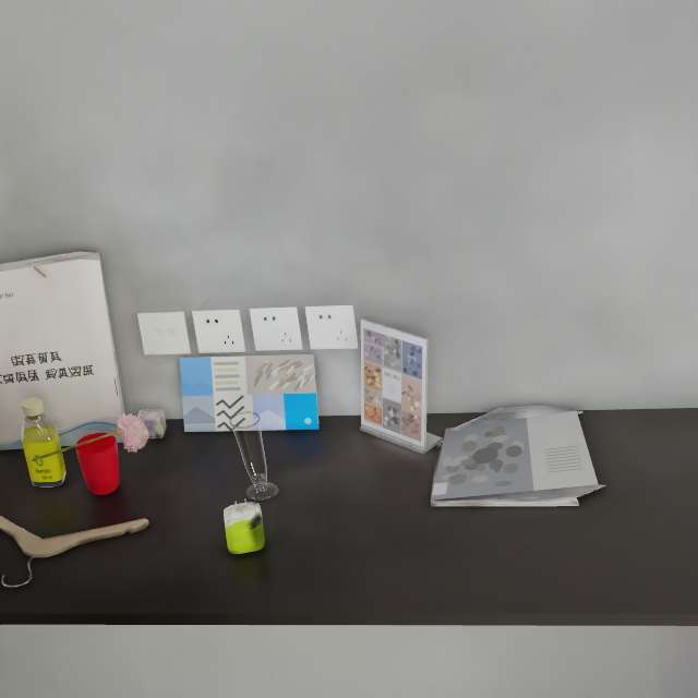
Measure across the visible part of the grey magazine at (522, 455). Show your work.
Actual span ≈ 26.8 cm
Endpoints: (436, 455), (590, 455)
Span in the image = 590 - 436 = 154 px
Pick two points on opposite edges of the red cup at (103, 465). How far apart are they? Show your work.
Actual span ≈ 6.5 cm
Endpoints: (82, 473), (118, 461)
Span in the image = √((118 - 82)² + (473 - 461)²) = 38 px
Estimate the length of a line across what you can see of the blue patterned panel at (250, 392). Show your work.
Actual span ≈ 24.7 cm
Endpoints: (182, 394), (316, 391)
Span in the image = √((316 - 182)² + (394 - 391)²) = 134 px
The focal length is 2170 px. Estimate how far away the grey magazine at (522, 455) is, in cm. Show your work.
Distance = focal length × actual span / span in the image = 2170 × 26.8 / 154 = 377.6 cm
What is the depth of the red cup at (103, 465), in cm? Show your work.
Distance = focal length × actual span / span in the image = 2170 × 6.5 / 38 = 371.2 cm
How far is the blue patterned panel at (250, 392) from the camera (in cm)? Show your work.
Distance = focal length × actual span / span in the image = 2170 × 24.7 / 134 = 400.0 cm
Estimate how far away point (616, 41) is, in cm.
352.3
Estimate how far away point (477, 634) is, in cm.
414.9
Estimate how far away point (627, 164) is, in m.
3.627
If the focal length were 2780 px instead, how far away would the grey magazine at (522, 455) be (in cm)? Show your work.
Distance = focal length × actual span / span in the image = 2780 × 26.8 / 154 = 483.8 cm
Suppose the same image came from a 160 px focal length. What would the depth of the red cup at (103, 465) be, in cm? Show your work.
Distance = focal length × actual span / span in the image = 160 × 6.5 / 38 = 27.4 cm
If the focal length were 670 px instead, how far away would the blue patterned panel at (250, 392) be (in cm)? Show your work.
Distance = focal length × actual span / span in the image = 670 × 24.7 / 134 = 123.5 cm
